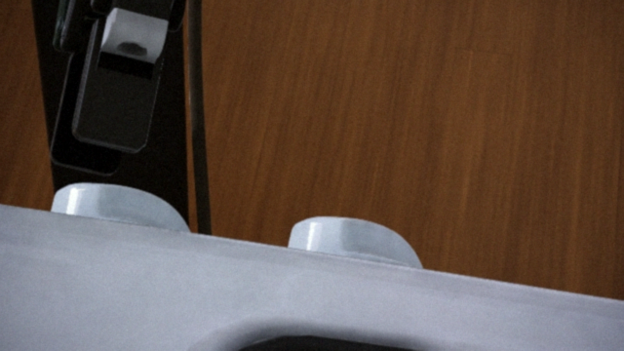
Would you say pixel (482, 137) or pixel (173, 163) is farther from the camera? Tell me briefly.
Depth comparison of pixel (482, 137) and pixel (173, 163): the farther is pixel (482, 137).
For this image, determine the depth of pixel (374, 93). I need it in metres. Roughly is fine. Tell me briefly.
Pixel (374, 93) sits 1.8 m from the camera.
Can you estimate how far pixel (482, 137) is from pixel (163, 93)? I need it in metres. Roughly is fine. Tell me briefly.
The actual distance between pixel (163, 93) and pixel (482, 137) is close to 0.7 m.
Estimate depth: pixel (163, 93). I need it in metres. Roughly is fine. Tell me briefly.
The range from the camera to pixel (163, 93) is 1.1 m.
